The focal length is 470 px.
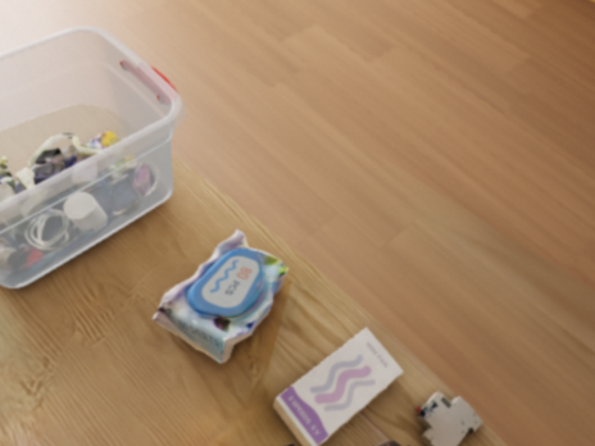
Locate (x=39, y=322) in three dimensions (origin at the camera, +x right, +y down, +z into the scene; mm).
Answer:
(-344, 135, 619)

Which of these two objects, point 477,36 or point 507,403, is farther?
point 477,36

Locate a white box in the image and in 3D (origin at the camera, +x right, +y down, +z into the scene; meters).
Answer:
(359, 358), at (0.082, 0.178, 0.595)

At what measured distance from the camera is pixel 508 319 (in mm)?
1192

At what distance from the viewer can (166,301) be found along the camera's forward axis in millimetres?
587

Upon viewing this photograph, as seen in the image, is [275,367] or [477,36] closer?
[275,367]

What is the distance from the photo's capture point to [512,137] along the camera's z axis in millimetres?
1597

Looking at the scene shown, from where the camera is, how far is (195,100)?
151.8cm

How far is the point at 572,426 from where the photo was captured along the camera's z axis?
3.438 feet

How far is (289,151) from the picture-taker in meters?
1.440

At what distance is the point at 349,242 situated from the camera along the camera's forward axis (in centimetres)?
127.4

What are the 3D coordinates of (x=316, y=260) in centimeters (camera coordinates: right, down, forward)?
(5.1, 10.5, 122.8)

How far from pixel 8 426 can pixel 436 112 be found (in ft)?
4.893

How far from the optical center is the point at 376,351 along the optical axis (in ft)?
1.977

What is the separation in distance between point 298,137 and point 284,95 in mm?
191

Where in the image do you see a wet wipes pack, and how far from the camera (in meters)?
(243,291), 0.612 meters

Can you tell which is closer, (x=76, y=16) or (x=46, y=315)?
(x=46, y=315)

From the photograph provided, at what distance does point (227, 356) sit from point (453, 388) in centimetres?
69.0

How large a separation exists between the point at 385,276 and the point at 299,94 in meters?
0.711
